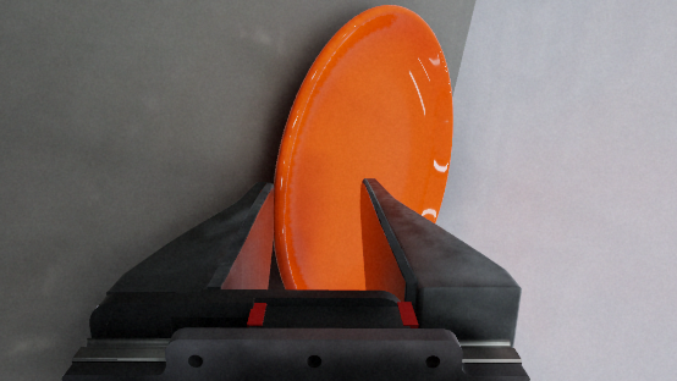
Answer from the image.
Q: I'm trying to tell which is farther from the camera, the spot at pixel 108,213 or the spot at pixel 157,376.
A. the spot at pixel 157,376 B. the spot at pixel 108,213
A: B
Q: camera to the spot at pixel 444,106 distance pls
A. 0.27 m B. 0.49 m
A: A
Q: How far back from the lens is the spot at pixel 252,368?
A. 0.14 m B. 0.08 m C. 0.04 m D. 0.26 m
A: B
